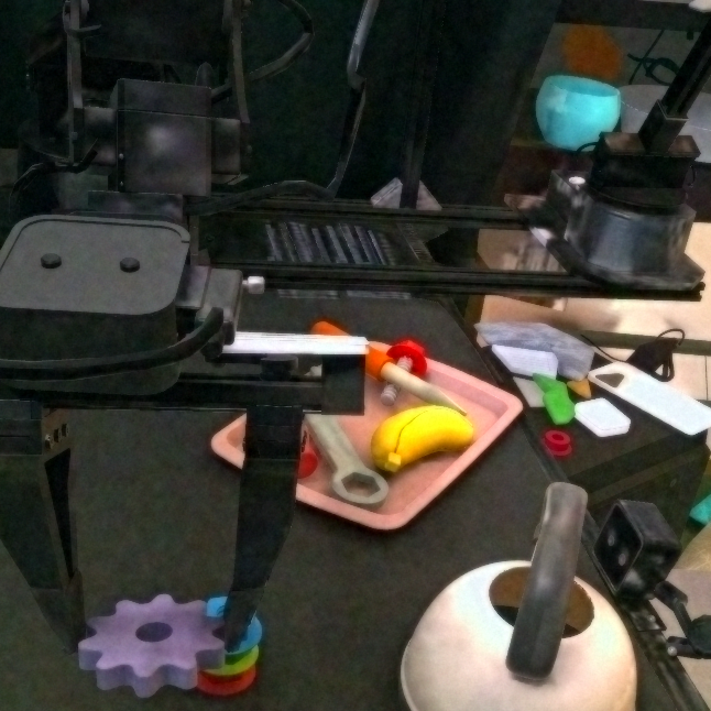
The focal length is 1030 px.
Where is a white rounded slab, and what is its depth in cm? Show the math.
Location: (641, 389)
Endpoints: (598, 368), (709, 426)
Size in pixels = sqrt((709 - 598)^2 + (426 - 368)^2) = 125 px
True size: about 15.0 cm
Depth = focal length * true size / size in pixels = 1030 * 15.0 / 125 = 123.6 cm
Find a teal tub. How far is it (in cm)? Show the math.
Location: (573, 104)
Endpoints: (536, 107), (617, 120)
Size in pixels = sqrt((617 - 536)^2 + (120 - 107)^2) = 82 px
True size: about 11.5 cm
Depth = focal length * true size / size in pixels = 1030 * 11.5 / 82 = 144.5 cm
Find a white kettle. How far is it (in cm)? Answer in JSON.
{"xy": [532, 658], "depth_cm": 46.2}
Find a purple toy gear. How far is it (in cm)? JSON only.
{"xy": [184, 646], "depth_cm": 37.3}
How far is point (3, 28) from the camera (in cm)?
98.6
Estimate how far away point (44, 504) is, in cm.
34.6
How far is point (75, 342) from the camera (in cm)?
25.6
